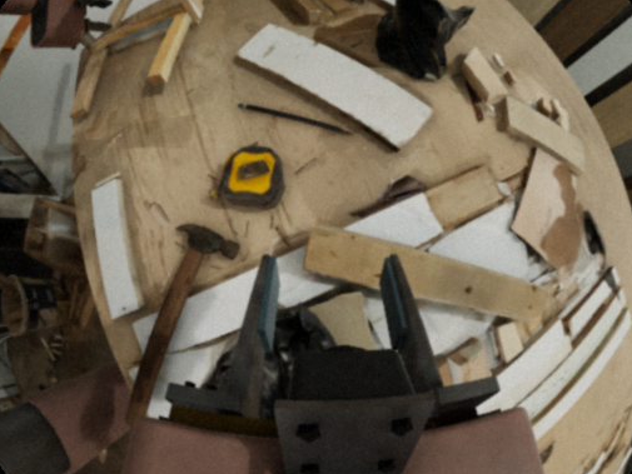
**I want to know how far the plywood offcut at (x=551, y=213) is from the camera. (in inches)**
About 13.4 in from the camera.

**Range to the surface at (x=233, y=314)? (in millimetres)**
It's about 316 mm away.

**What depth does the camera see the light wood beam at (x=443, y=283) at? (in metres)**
It's roughly 0.286 m from the lens.

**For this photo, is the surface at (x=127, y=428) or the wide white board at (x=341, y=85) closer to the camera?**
Should be the wide white board at (x=341, y=85).

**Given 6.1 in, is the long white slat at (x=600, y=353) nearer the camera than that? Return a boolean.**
false

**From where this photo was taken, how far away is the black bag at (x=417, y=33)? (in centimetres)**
Looks like 30.6 cm.

